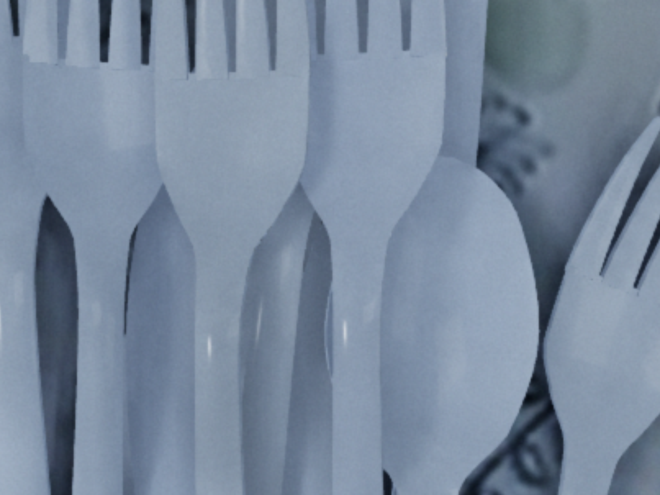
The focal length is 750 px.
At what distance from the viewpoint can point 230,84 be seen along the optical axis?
0.109 m

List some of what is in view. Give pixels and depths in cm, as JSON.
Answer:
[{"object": "white fork", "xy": [598, 395], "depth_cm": 12.3}]

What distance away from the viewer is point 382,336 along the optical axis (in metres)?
0.116

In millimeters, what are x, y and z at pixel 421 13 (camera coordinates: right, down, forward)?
(13, -32, 105)

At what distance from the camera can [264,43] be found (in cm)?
10.6

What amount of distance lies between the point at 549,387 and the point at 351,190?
0.148 feet

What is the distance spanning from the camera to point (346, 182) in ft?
0.358

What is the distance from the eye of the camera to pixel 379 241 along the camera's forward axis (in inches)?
4.16

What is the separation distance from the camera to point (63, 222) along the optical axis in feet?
0.387

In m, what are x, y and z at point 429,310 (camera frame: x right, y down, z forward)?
(0.015, 0.010, 0.118)

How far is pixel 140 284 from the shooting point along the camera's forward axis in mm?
115

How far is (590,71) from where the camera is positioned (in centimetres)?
12.5

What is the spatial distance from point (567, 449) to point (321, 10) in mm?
78

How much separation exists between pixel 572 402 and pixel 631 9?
6.4 centimetres

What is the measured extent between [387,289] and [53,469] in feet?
0.200

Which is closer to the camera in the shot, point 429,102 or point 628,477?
point 429,102
